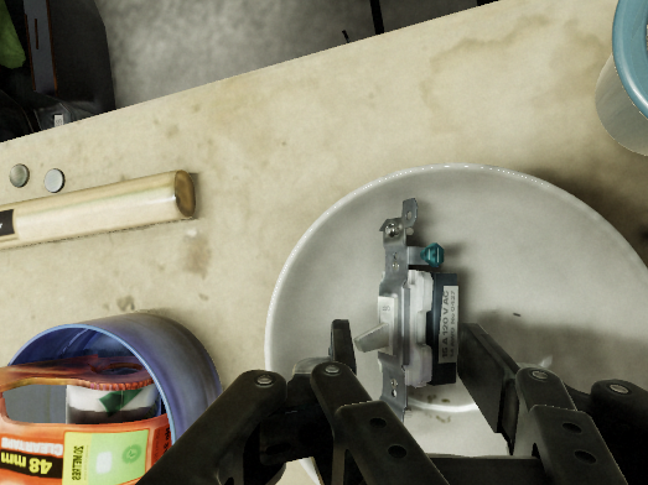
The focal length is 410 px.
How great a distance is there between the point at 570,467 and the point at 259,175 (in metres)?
0.188

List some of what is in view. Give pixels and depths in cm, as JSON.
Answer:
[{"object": "light switch", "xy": [425, 318], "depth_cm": 16.9}, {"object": "wooden handled hammer", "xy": [63, 223], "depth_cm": 23.6}]

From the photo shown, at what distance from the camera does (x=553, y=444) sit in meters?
0.084

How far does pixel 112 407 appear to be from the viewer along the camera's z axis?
197 mm

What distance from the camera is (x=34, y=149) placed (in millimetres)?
270

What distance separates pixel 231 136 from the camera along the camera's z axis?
233 millimetres

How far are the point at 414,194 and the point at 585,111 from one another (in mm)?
91

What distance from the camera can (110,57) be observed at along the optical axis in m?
1.352

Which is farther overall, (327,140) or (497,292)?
(327,140)

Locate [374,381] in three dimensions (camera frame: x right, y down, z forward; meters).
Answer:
(0.024, 0.066, 0.200)

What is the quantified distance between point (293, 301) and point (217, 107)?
0.127 m

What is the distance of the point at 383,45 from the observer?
0.691 ft

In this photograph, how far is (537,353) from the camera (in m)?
0.182

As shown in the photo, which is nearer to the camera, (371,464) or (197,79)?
(371,464)

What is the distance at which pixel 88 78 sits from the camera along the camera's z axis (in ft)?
3.841

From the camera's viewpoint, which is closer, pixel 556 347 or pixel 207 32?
pixel 556 347

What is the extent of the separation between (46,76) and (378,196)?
3.897 feet

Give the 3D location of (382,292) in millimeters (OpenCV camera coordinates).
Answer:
(26, 22, 182)
